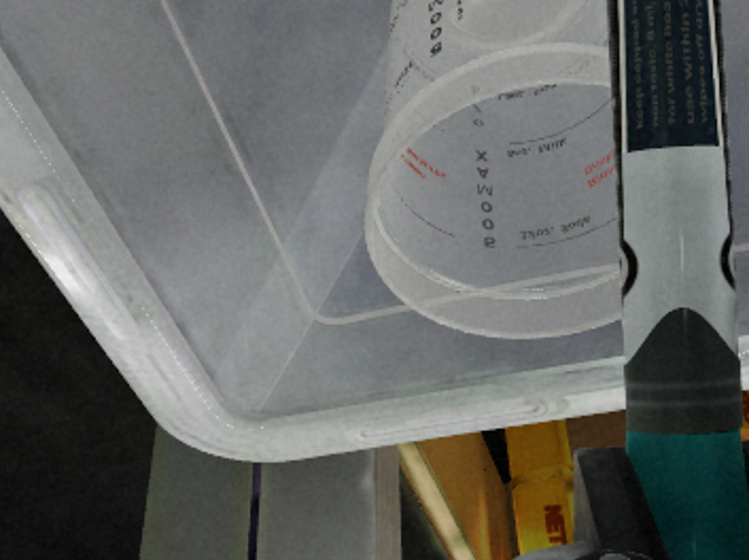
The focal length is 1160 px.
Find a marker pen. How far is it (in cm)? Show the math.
Pixel: (671, 41)
Edges: (617, 216), (731, 210)
Size in the image = √((731 - 617)² + (216 - 210)²) = 114 px
Real size ≈ 1.5 cm
Depth = focal length × real size / size in the image = 1160 × 1.5 / 114 = 15.3 cm
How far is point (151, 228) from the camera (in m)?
0.438
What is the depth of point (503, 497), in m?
1.714
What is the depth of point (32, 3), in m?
0.360
